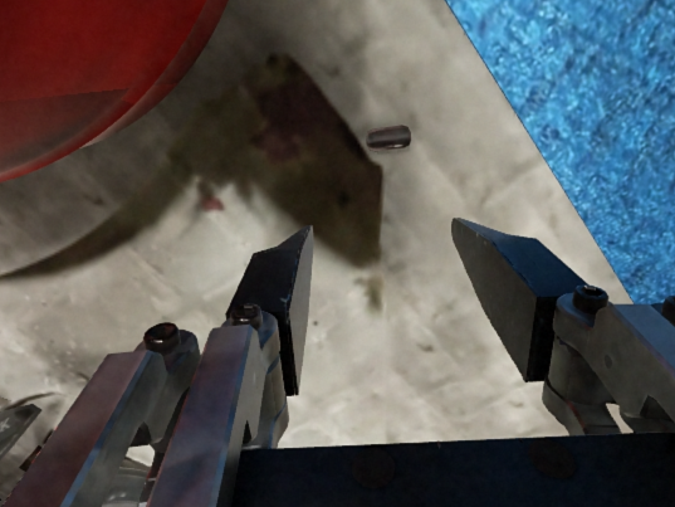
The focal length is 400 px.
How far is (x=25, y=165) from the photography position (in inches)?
11.69

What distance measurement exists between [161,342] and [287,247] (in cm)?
4.5

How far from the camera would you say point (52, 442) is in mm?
44

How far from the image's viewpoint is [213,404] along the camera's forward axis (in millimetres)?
47

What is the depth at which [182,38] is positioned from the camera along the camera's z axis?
0.265 m

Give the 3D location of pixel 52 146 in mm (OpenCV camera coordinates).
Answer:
(-195, -75, 275)

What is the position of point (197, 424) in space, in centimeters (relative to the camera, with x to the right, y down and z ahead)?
(-1.4, 1.7, 4.4)

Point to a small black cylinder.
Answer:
(390, 136)

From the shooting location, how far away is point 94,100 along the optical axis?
9.55 inches

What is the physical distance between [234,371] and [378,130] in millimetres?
330

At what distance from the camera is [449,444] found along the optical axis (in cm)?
4.8

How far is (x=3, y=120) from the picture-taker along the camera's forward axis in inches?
7.24

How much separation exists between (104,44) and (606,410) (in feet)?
0.816

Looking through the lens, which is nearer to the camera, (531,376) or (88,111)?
(531,376)

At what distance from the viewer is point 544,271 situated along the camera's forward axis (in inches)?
3.30

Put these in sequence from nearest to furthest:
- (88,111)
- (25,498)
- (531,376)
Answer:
1. (25,498)
2. (531,376)
3. (88,111)

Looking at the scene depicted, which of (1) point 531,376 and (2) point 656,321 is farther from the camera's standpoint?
(1) point 531,376

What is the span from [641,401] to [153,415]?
0.207 feet
